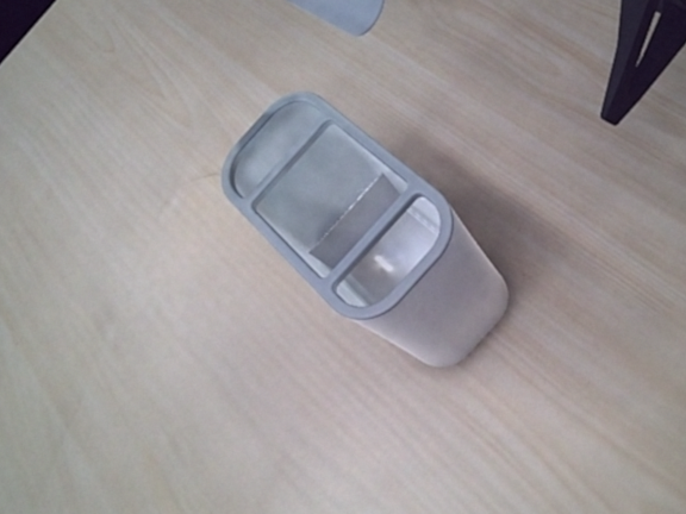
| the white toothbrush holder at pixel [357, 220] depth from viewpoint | 49.6 centimetres |
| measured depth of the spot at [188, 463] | 52.2 centimetres |
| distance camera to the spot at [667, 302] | 41.8 centimetres |
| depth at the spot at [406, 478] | 44.9 centimetres |
